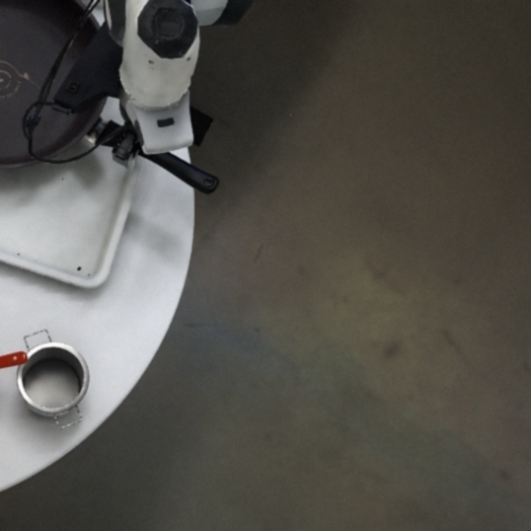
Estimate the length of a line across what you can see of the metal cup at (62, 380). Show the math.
Physical size: about 9.6 cm
Opposite edges: (16, 372), (88, 385)
Size in pixels = sqrt((88 - 16)^2 + (385 - 372)^2) = 73 px
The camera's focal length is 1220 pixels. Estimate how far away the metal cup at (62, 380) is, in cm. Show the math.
Depth = focal length * physical size / size in pixels = 1220 * 9.6 / 73 = 160.4 cm
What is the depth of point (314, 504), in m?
2.403
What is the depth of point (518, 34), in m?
2.746
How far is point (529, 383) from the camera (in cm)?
251.8
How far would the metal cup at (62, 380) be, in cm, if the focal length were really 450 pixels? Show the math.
Depth = focal length * physical size / size in pixels = 450 * 9.6 / 73 = 59.2 cm
